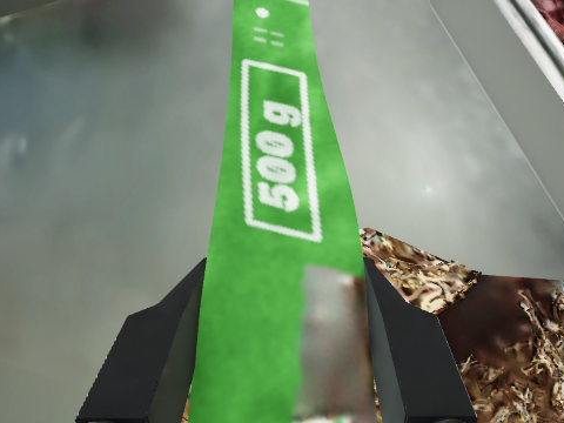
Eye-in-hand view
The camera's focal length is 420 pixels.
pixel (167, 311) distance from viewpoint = 9.9 centimeters
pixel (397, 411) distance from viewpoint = 7.9 centimeters
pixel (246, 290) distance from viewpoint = 11.9 centimeters
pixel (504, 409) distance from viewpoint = 23.3 centimeters
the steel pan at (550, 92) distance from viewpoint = 23.8 centimeters
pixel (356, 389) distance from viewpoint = 10.8 centimeters
